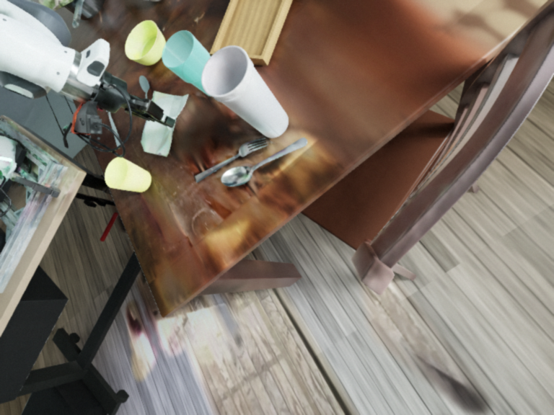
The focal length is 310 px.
Estimate how far from the lens the yellow cup at (x=126, y=178) is.
around 28.4 inches
Estimate how far from the lens point (x=287, y=118) is.
around 26.0 inches
Estimate how far from the lens the spoon at (x=239, y=174) is.
around 27.1 inches
Estimate how far from the lens the tall gray cup at (x=240, y=86) is.
around 19.2 inches
Estimate how far from the lens the wooden tray at (x=271, y=44) is.
around 28.0 inches
